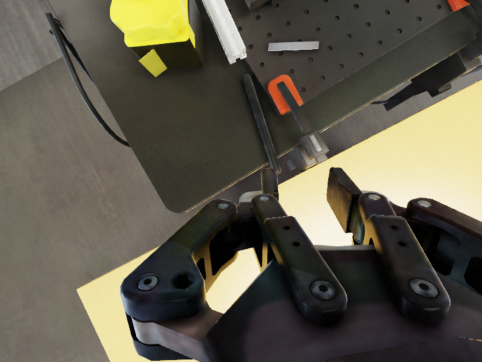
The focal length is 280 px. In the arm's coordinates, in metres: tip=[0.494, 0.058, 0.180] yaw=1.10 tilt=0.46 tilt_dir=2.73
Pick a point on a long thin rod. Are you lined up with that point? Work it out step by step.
Long thin rod: pixel (263, 136)
Where the gripper would land: (277, 185)
Error right in the image ≈ -0.018 m
Error up in the image ≈ 0.057 m
Image right, in the arm's axes = (cos(yaw), sin(yaw)) = (cos(1.10), sin(1.10)) = (0.454, 0.891)
Image up, in the arm's axes = (-sin(yaw), cos(yaw)) = (-0.891, 0.454)
Move = error right × image right + error up × image up = -0.018 × (0.454, 0.891) + 0.057 × (-0.891, 0.454) = (-0.059, 0.010) m
Goal = tip + move = (0.494, 0.058) + (-0.059, 0.010) = (0.435, 0.068) m
Length of the move = √((-0.059)² + 0.010²) = 0.060 m
Lined up (within 0.02 m)? 0.060 ≥ 0.02, so no
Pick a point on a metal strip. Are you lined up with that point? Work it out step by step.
Metal strip: pixel (311, 44)
Where the gripper would land: (277, 185)
Error right in the image ≈ 0.037 m
Error up in the image ≈ 0.160 m
Image right, in the arm's axes = (cos(yaw), sin(yaw)) = (cos(1.10), sin(1.10)) = (0.454, 0.891)
Image up, in the arm's axes = (-sin(yaw), cos(yaw)) = (-0.891, 0.454)
Move = error right × image right + error up × image up = 0.037 × (0.454, 0.891) + 0.160 × (-0.891, 0.454) = (-0.126, 0.106) m
Goal = tip + move = (0.494, 0.058) + (-0.126, 0.106) = (0.368, 0.164) m
Length of the move = √((-0.126)² + 0.106²) = 0.165 m
Lined up (within 0.02 m)? 0.165 ≥ 0.02, so no
